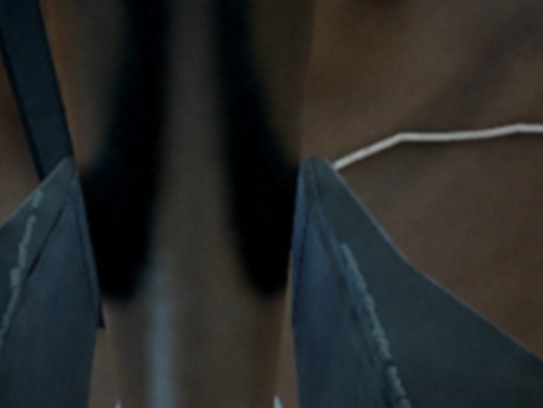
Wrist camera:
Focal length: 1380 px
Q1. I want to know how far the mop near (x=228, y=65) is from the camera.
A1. 4.0 inches

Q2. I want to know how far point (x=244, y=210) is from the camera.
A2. 4.8 inches

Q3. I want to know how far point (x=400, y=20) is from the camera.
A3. 49.2 inches

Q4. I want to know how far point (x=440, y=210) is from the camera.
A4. 46.0 inches

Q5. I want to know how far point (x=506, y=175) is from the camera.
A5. 46.5 inches

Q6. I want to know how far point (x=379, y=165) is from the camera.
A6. 46.7 inches

